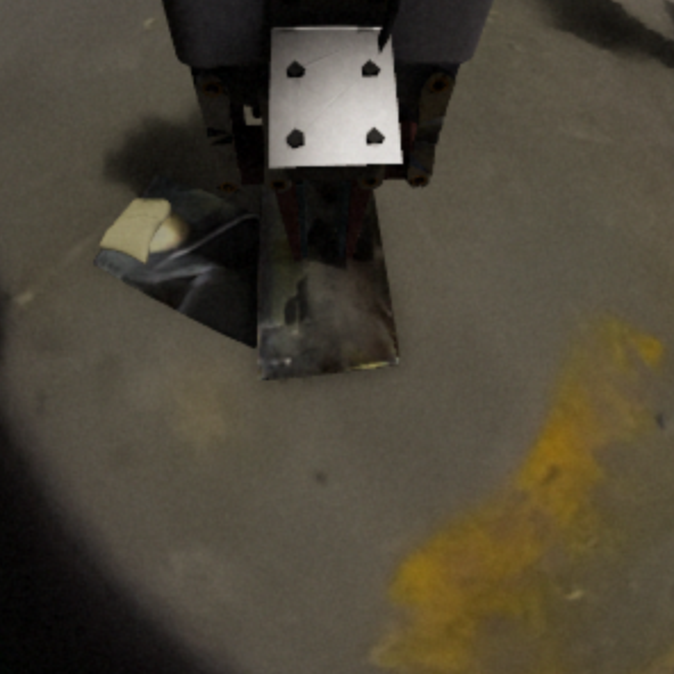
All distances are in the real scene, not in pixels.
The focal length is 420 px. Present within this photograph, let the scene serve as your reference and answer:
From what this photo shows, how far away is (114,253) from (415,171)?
179 millimetres

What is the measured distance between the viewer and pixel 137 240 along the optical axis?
21.8cm

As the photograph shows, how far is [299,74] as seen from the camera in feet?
0.245

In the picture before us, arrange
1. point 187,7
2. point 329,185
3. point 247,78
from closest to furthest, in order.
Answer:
1. point 187,7
2. point 247,78
3. point 329,185

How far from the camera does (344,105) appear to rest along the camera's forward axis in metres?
0.077

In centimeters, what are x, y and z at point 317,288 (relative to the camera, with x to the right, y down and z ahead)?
(-1.0, -2.5, 21.9)

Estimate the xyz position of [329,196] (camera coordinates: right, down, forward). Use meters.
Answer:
(-0.005, -0.081, 0.237)

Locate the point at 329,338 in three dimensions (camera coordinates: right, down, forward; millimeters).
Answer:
(-4, 1, 210)

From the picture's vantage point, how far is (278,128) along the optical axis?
77 mm

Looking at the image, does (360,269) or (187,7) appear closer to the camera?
(187,7)

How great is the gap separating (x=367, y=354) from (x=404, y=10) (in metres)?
0.157

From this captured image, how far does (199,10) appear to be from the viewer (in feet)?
0.232

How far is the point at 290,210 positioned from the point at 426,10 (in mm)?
103

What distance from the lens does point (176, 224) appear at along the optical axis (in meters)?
0.227

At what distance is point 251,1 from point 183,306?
16.7 centimetres

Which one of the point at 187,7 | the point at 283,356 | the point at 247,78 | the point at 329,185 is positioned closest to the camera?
the point at 187,7

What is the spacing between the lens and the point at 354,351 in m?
0.209

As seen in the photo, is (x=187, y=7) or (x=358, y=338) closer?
(x=187, y=7)

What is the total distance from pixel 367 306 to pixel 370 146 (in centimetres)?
14.0

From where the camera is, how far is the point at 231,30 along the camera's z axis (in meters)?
0.077

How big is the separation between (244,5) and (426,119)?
68 millimetres

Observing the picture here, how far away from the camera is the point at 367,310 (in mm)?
215
